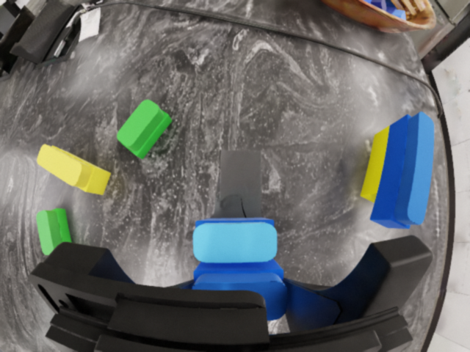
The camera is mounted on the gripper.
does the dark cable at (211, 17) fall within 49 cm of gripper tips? yes
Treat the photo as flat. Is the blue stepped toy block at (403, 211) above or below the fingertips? The blue stepped toy block at (403, 211) appears above the fingertips in the photo.
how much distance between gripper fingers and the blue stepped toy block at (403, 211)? 16 cm in a straight line.
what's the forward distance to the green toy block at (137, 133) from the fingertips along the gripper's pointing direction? 12 cm from the fingertips.
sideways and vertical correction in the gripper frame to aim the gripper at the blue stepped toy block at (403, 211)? It's 15 cm right and 4 cm up.
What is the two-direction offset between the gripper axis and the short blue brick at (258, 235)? I'd say 2 cm right and 4 cm up.
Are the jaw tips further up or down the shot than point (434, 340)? The jaw tips are further up in the shot.
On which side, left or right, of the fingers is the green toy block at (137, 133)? It's left for the green toy block at (137, 133).
